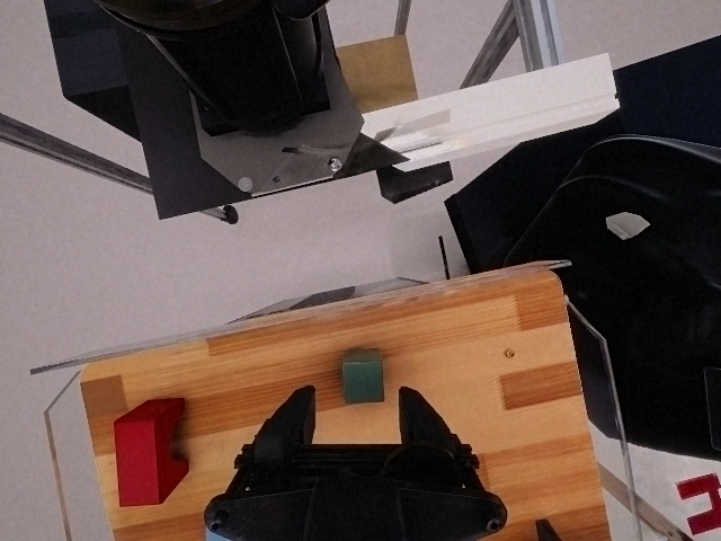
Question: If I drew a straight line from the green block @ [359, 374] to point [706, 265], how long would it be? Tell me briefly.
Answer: About 303 millimeters apart.

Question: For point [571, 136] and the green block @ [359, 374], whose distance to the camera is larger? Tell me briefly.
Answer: Point [571, 136].

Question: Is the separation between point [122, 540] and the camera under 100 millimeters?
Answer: No

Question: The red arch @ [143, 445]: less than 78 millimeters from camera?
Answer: No

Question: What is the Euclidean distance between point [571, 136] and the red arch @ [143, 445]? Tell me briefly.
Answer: About 515 millimeters.

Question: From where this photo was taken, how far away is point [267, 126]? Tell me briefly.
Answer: 166 millimeters or so.

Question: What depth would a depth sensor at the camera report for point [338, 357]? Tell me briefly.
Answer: The depth is 206 millimeters.

